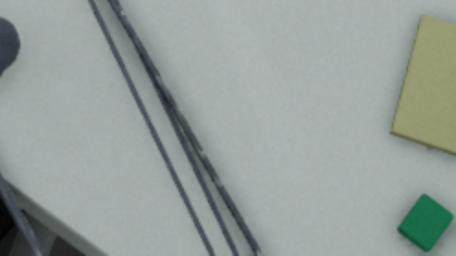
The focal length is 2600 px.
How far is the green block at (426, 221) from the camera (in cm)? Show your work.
Physical size ≈ 2.5 cm
Edges: (411, 241), (439, 204)
Size in the image = √((439 - 411)² + (241 - 204)²) = 46 px
Depth = focal length · physical size / size in the image = 2600 · 2.5 / 46 = 141.3 cm
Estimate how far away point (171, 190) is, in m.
1.33
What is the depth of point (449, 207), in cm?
134.0
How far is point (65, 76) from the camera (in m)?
1.34
